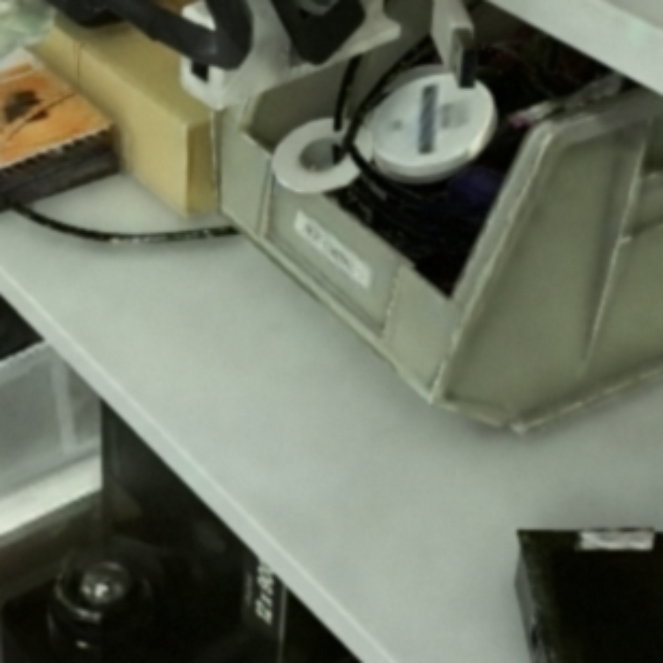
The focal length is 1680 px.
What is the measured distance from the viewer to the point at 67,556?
1.137 metres

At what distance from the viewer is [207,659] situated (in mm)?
1066

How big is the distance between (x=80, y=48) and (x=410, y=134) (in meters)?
0.251

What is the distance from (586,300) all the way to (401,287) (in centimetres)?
9.4

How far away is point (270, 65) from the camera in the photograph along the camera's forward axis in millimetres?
450

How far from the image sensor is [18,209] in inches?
35.88

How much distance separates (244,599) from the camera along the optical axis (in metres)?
0.994

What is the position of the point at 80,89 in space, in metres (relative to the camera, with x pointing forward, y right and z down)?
(1.000, -0.151, -0.146)

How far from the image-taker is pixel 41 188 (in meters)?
0.953

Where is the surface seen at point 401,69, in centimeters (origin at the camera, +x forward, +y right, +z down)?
(84.6, 3.5, -13.2)

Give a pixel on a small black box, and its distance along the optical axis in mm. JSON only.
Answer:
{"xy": [595, 582], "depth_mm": 707}

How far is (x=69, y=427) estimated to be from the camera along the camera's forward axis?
3.670 ft

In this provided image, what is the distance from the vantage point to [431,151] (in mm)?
818
